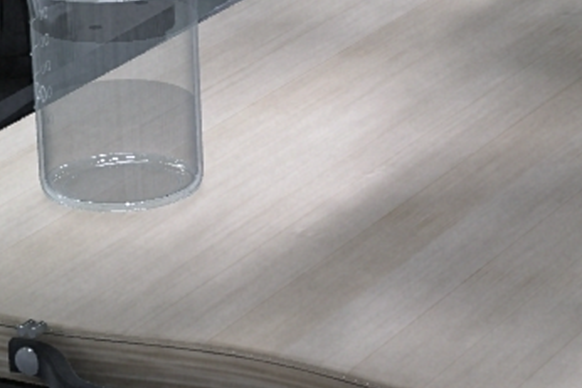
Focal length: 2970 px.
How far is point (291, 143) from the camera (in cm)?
80.2
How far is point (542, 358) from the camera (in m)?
0.661
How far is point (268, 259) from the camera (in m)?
0.722
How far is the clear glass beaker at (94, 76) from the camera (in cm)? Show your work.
Actual size: about 4.2 cm
Edges: (34, 76), (199, 76)
Apparent size = 199 - 34 = 165 px
Depth = focal length * actual size / apparent size = 2970 * 4.2 / 165 = 75.6 cm
